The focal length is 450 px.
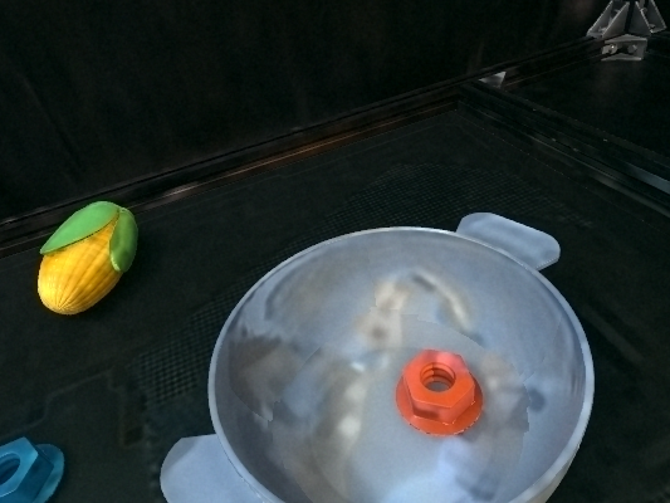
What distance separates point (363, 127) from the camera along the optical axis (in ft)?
1.224

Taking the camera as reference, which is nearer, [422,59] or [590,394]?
[590,394]

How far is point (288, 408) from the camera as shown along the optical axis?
0.176 metres

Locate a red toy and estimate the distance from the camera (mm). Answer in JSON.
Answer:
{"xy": [431, 409], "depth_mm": 161}

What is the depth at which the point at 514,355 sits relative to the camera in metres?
0.170

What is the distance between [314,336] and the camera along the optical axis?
0.195 m

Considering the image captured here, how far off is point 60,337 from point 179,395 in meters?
0.091

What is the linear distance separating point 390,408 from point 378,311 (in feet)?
0.142

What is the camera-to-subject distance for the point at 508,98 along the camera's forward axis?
0.344 metres

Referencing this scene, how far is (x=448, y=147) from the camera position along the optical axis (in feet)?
1.103

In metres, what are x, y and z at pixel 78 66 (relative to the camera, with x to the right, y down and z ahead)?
(-0.167, -0.121, 0.292)

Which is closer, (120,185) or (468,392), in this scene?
(468,392)

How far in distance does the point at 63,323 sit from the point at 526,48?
430 mm

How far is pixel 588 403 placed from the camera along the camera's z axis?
4.50 inches

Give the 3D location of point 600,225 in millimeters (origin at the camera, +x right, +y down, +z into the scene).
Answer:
(143, -14, 242)

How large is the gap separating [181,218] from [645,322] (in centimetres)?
27.9

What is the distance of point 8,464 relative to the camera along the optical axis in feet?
0.582
